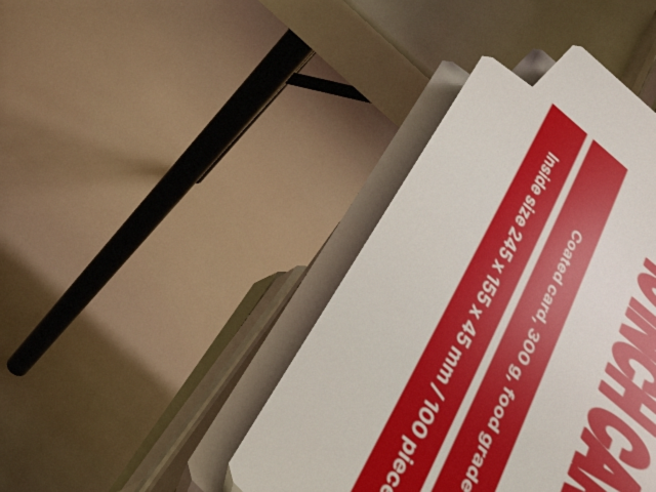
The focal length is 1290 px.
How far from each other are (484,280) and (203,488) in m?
0.139

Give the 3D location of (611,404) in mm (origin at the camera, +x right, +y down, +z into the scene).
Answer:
(103, 58, 468)

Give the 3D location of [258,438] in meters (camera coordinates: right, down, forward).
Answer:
(-0.020, 0.057, 0.381)

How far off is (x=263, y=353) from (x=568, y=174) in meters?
0.170

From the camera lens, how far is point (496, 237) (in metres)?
0.480

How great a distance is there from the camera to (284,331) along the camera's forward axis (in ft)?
1.402

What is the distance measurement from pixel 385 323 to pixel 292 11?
36.9 cm

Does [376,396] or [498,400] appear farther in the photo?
[498,400]

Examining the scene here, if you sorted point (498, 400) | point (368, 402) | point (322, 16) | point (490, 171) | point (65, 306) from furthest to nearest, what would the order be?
point (65, 306), point (322, 16), point (490, 171), point (498, 400), point (368, 402)

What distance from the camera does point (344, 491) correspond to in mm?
387

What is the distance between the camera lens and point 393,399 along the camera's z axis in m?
0.415

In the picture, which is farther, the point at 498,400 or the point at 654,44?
the point at 654,44

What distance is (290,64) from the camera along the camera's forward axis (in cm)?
92.3

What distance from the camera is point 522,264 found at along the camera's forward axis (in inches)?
18.91

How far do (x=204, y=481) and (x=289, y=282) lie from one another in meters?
0.287

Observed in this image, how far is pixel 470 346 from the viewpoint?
0.445 m

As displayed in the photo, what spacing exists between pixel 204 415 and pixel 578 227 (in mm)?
173

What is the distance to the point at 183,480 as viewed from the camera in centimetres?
38.8

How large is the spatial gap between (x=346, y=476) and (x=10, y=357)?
0.974 m

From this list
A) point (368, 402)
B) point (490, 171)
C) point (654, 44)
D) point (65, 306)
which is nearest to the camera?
point (368, 402)

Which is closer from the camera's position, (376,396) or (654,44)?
(376,396)

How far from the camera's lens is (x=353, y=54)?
29.83 inches

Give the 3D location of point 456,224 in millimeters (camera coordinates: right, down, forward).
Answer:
(47, -8, 472)
